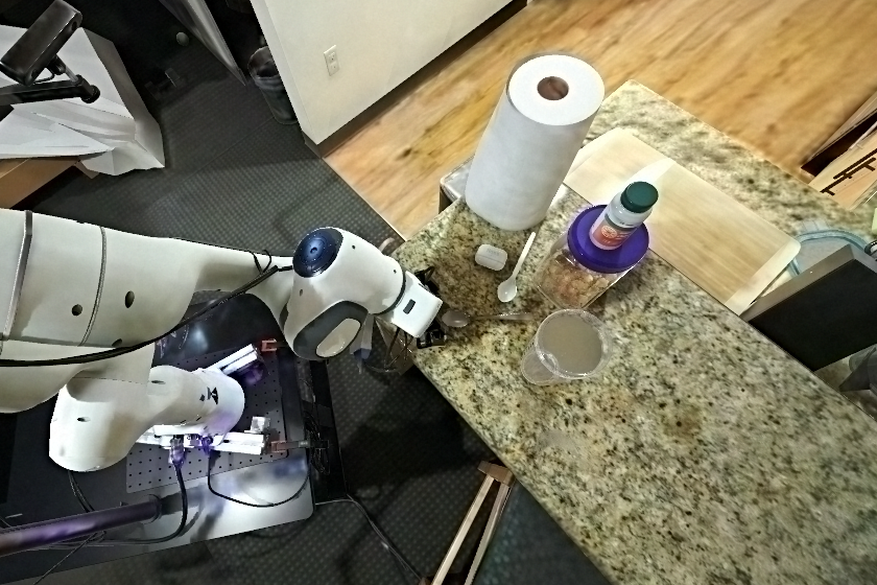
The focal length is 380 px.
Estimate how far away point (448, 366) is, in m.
0.73
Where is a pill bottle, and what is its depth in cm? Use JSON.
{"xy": [610, 232], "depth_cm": 54.4}
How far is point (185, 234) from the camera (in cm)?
207.1
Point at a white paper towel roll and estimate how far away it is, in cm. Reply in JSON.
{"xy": [548, 94], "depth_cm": 58.9}
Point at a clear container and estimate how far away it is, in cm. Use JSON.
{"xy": [550, 349], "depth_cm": 69.7}
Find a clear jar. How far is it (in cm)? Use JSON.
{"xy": [570, 285], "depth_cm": 64.9}
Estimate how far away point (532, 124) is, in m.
0.55
